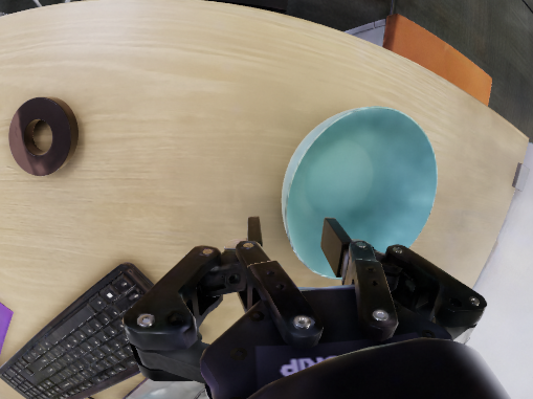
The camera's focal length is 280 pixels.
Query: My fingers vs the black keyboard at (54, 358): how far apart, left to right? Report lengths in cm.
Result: Approximately 32 cm left.
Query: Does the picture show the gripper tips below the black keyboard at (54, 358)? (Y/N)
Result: N.
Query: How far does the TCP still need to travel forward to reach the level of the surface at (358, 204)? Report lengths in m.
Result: That'd be 0.13 m.
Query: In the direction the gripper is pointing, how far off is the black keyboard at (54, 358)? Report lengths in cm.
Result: About 5 cm, forward only.
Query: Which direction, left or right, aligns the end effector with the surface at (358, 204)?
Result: I'd say right.
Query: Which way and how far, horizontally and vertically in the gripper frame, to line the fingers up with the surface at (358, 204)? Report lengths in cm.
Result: The alignment correction needed for the surface at (358, 204) in the tool frame is 10 cm right and 3 cm down.
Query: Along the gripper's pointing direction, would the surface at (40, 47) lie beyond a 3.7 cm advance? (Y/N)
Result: Y
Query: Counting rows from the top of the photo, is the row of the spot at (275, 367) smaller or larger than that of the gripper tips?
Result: The row number is larger for the spot at (275, 367).
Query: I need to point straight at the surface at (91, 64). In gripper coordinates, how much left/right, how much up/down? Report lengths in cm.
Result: Move the gripper 17 cm left and 13 cm up.
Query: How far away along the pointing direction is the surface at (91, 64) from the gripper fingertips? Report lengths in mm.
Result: Roughly 80 mm ahead of the tips.
